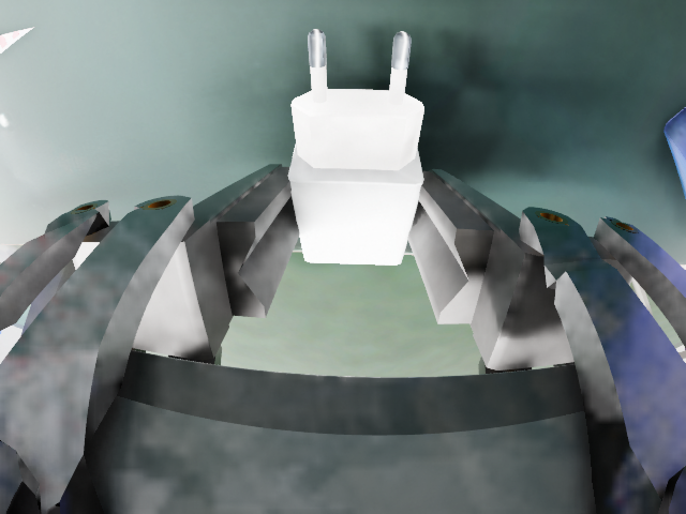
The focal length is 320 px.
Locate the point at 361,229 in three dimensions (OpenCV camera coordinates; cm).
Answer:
(0.6, -0.9, 10.0)

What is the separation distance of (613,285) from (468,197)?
0.160 ft

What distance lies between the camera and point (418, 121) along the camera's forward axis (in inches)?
2.97

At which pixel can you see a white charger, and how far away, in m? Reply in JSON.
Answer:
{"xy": [340, 192], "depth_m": 0.086}

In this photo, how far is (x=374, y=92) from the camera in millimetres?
76

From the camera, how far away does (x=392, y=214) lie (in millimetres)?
93

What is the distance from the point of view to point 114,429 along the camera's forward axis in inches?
0.59

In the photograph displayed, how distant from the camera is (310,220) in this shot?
0.096 metres

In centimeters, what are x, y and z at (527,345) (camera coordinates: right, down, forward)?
(3.3, 1.6, 4.8)

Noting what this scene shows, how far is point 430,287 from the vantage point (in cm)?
7.1

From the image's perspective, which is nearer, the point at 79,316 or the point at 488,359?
the point at 79,316

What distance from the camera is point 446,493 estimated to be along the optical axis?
13mm

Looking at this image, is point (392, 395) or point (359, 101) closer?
point (392, 395)

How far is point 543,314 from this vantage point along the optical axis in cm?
4.5

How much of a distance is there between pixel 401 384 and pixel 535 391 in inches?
0.42

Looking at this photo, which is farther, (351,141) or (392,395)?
(351,141)

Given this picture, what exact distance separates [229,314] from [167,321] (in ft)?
0.050

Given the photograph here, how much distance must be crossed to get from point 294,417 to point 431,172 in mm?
96
